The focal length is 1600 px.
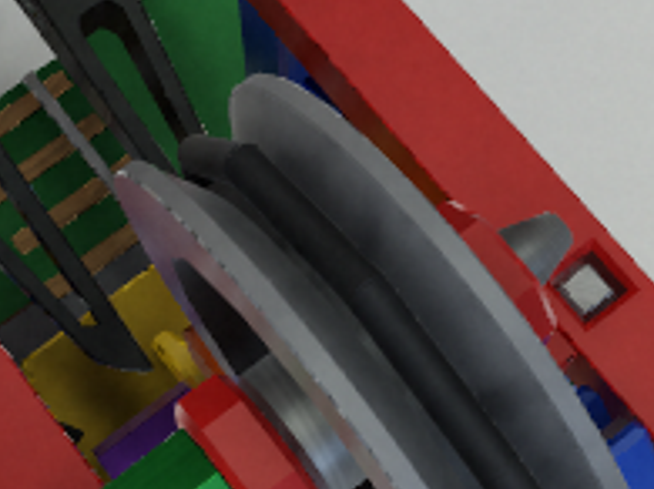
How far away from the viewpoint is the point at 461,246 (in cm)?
14.3

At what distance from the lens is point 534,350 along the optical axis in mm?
143

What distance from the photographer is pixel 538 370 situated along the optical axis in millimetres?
143

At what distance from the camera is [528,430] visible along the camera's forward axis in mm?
148

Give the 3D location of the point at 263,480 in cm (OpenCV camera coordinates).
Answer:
(-0.6, 2.4, 16.2)

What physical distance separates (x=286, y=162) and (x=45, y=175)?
202mm

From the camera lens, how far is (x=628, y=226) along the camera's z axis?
0.405m

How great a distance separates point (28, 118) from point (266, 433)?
0.208 meters

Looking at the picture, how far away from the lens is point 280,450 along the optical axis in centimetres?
16.3

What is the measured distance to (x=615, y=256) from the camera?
0.709 feet

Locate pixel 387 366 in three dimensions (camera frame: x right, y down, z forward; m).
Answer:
(0.006, 0.011, 0.148)

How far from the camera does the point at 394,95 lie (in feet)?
0.730

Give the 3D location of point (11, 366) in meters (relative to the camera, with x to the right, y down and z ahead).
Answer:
(-0.042, 0.016, 0.211)

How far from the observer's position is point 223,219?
5.94 inches
